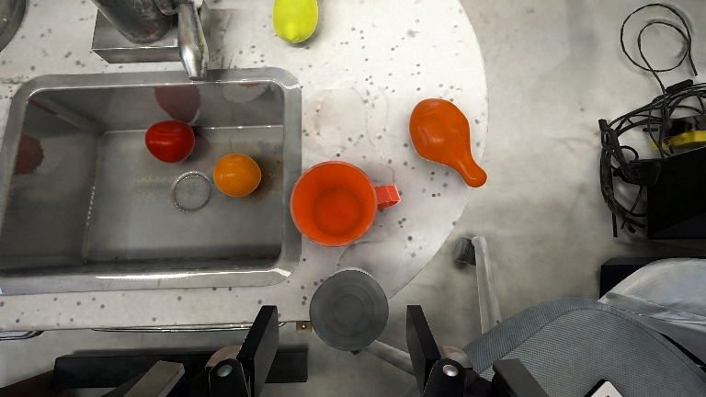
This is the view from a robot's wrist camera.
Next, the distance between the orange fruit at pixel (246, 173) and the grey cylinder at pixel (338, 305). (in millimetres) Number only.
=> 167
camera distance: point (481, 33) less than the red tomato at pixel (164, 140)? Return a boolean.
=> false
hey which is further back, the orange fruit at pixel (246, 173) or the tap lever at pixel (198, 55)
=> orange fruit
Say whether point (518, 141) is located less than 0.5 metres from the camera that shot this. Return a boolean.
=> false
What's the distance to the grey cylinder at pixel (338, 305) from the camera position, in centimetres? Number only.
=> 16.3
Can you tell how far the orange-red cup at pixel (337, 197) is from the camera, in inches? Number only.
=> 9.2
